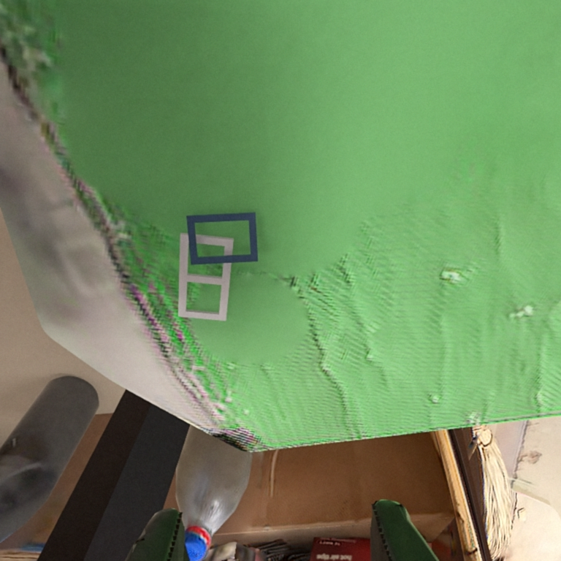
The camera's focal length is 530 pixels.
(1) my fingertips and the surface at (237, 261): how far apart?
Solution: 77 mm
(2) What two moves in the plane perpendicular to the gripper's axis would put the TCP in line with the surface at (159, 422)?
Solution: 85 mm left / 213 mm down
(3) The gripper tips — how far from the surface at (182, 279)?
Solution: 85 mm
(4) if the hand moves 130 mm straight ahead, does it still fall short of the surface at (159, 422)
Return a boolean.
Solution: true
